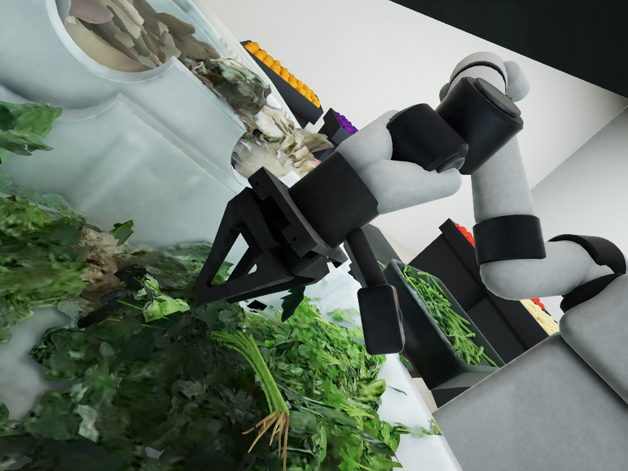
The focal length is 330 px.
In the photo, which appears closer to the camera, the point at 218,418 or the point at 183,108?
the point at 218,418

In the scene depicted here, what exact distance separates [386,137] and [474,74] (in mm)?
175

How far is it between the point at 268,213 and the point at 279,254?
3.3 cm

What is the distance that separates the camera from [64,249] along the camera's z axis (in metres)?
0.282

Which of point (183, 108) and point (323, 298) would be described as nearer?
point (183, 108)

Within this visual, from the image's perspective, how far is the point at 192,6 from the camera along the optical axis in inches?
23.98

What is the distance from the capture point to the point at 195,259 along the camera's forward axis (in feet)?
1.169

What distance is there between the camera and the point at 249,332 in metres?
0.460

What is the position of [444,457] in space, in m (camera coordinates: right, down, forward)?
(0.146, 0.249, 0.374)

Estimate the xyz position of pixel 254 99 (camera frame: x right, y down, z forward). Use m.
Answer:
(-0.099, -0.228, 0.557)

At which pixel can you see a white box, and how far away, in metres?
(35, 57), 0.264 metres

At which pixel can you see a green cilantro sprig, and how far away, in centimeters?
(335, 397), 34.4 centimeters

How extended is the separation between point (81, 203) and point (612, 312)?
628mm

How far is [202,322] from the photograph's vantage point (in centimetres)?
31.7

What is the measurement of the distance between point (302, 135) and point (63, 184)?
0.391 metres

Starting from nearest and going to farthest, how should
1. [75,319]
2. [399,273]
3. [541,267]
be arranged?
[75,319] → [541,267] → [399,273]

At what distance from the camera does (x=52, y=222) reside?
10.86 inches

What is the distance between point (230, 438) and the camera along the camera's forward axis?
0.873 ft

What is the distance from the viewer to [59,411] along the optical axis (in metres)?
0.225
